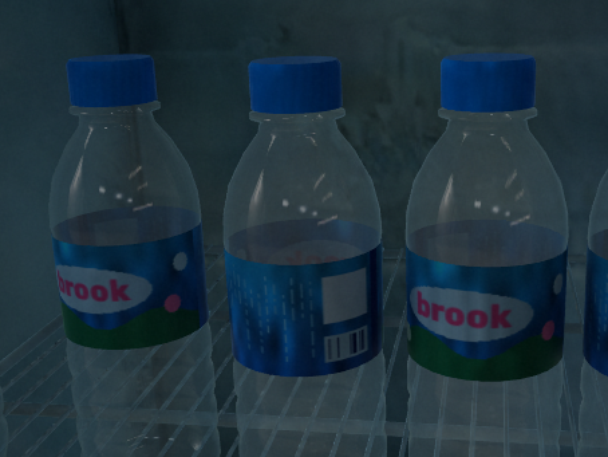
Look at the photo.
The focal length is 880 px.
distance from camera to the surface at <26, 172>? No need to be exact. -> 56 cm
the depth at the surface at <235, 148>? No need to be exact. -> 69 cm
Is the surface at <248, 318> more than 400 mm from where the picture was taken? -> no
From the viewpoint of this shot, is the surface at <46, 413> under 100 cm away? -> yes
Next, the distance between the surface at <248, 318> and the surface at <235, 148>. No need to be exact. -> 41 cm
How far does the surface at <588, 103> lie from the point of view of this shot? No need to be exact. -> 63 cm
